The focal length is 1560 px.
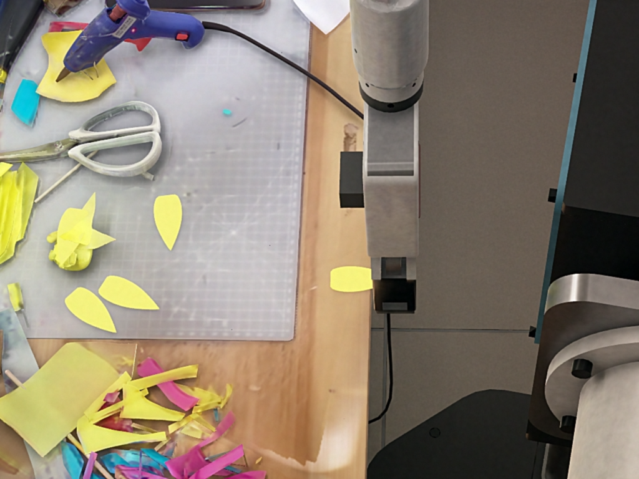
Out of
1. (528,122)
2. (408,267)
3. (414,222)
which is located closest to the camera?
(414,222)

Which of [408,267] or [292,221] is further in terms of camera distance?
[292,221]

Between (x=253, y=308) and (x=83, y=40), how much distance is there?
1.031 ft

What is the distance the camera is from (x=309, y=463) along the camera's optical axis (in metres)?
1.310

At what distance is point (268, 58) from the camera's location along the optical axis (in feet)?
5.003

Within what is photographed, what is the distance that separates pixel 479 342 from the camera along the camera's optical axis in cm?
218.0

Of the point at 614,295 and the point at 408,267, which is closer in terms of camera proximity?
the point at 614,295

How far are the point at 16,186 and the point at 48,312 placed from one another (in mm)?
137

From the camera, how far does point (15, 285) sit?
1.408 metres

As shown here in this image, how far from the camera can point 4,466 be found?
1.312 meters

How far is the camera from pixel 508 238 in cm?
226.2

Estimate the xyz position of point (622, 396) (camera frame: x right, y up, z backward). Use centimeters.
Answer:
(14.5, -7.5, -74.5)

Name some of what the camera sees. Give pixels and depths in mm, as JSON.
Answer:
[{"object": "small yellow foam flower", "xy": [84, 256], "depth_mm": 1398}, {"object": "yellow foam petal", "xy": [338, 280], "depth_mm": 1396}, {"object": "white scissors", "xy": [104, 140], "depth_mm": 1479}, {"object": "yellow foam offcuts", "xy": [135, 396], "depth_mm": 1341}]

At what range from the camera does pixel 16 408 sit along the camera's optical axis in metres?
1.321

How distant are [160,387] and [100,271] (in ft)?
0.441

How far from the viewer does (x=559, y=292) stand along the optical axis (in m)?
0.741

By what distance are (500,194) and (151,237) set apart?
97.0cm

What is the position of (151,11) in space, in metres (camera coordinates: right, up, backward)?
(-0.162, 0.219, -1.498)
